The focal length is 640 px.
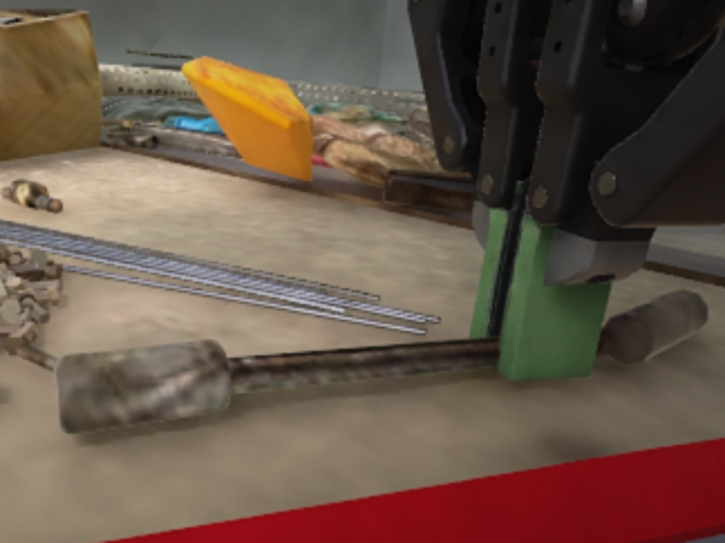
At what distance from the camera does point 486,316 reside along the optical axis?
0.163 m

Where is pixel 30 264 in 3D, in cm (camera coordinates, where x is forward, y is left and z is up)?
(19.1, 10.3, 0.2)

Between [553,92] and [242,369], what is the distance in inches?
3.34

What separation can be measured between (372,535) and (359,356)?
0.060 m

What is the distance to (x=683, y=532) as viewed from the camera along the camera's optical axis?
93 millimetres

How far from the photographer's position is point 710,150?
10.8cm

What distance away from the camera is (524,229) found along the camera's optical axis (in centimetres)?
14.9

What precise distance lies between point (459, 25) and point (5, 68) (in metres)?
0.304

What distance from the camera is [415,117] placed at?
0.671 m

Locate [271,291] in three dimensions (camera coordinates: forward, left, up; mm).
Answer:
(205, 30, -7)

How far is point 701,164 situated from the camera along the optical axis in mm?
110

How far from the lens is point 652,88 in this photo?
0.443 ft

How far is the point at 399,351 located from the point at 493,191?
45 mm

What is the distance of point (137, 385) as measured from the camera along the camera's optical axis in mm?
119

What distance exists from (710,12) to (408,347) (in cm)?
8.8

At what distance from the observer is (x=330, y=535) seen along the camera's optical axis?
0.280ft

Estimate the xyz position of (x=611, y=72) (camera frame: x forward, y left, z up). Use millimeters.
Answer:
(130, -48, 38)
